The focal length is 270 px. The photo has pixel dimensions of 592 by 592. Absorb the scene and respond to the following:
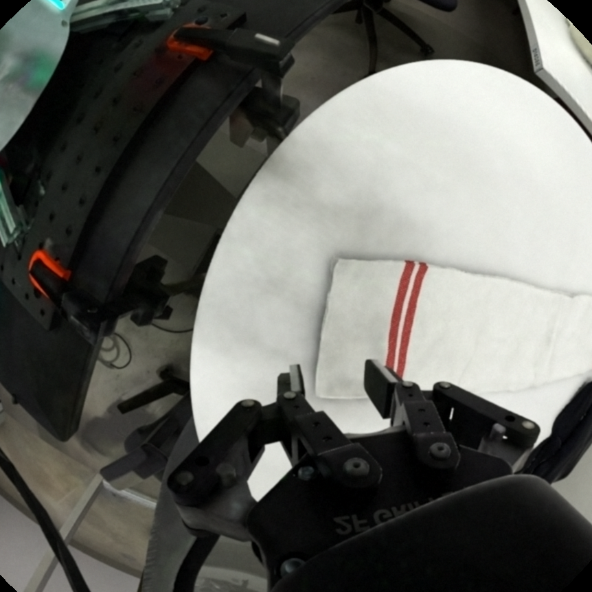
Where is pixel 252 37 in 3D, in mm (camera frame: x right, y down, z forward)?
(-25, -155, 110)

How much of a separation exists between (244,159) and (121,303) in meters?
0.755

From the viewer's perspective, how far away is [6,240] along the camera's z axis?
0.128 m

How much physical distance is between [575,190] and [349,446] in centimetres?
48.4

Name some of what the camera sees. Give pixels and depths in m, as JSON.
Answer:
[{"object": "black cloth", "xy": [554, 463], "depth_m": 0.293}, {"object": "white towel", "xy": [441, 324], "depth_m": 0.247}]

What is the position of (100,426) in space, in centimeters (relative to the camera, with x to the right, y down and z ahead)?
(-102.8, 68.6, 106.8)

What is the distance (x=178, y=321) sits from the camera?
99.1cm

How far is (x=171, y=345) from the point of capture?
100.7 centimetres

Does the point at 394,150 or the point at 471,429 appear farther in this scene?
the point at 394,150

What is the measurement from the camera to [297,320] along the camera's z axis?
0.246 meters

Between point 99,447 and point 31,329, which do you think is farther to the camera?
point 99,447

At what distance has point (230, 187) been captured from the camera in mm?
812

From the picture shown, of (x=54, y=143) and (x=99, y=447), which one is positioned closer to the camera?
(x=54, y=143)

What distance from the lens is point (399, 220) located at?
0.234 metres

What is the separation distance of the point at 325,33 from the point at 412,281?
1259 mm

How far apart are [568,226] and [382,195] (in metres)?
0.313

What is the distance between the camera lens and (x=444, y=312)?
245 mm

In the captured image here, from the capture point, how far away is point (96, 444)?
1090mm
